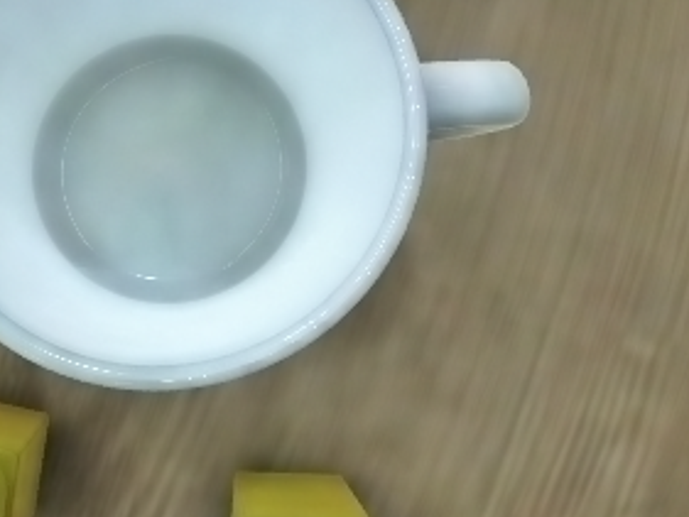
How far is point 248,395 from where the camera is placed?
0.193 m

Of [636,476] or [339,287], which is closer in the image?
[339,287]

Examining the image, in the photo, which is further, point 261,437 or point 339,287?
point 261,437

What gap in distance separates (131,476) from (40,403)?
0.033m

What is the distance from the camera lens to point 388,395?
20.2 cm

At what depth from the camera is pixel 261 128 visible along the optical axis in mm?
185

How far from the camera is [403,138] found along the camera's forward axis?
0.347 feet

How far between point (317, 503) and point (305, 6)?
11.7 centimetres

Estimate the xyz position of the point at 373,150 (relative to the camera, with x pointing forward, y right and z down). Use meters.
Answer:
(0.121, 0.005, -0.018)

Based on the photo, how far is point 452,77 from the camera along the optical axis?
4.78 inches

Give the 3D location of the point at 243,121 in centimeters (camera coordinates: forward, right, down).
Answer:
(18.4, -2.5, -3.6)

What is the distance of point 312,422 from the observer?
197 millimetres

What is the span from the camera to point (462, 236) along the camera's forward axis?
0.672 ft

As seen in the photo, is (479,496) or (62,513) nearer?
(62,513)

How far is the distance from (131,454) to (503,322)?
11.3 centimetres

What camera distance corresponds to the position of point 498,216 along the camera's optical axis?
0.207 m
